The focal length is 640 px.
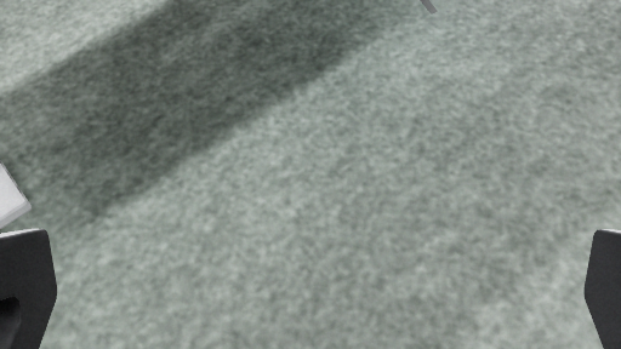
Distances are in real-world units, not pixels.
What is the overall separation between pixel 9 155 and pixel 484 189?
735 mm

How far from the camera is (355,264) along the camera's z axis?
886 millimetres

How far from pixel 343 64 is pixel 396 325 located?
450 millimetres

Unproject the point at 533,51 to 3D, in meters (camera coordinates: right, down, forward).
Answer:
(0.368, -0.203, 1.065)

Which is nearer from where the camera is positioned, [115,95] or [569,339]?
[569,339]

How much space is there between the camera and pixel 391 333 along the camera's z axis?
2.734ft

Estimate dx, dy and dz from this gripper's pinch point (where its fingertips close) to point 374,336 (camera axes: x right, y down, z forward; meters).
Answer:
(0.080, 0.193, 0.713)

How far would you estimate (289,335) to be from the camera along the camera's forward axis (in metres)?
0.840

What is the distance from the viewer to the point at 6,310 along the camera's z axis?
0.349 feet

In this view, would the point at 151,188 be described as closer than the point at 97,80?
Yes

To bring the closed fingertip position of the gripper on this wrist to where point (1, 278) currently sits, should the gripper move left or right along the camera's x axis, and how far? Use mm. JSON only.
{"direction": "left", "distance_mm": 50}

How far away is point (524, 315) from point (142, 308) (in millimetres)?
506

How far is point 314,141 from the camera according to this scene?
3.272 ft

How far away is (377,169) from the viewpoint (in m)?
0.964

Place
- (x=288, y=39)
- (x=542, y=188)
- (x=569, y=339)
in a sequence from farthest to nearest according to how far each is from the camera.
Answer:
(x=288, y=39)
(x=542, y=188)
(x=569, y=339)

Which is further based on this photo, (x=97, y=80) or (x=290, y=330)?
(x=97, y=80)

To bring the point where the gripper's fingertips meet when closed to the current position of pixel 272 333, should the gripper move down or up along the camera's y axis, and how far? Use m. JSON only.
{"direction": "down", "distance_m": 0.192}

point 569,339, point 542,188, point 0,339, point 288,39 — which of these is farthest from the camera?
point 288,39

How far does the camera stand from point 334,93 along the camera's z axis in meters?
1.043

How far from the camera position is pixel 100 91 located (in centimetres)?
107.5

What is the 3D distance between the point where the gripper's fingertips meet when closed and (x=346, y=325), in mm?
747

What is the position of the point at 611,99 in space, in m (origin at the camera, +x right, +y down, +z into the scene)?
(0.470, -0.116, 1.005)

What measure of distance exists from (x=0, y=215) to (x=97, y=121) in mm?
210

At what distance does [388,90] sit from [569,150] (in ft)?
0.951

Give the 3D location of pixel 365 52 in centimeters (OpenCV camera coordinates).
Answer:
(9.3, -20.5, 108.5)

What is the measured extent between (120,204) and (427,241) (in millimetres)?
452

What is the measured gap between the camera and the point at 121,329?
858mm
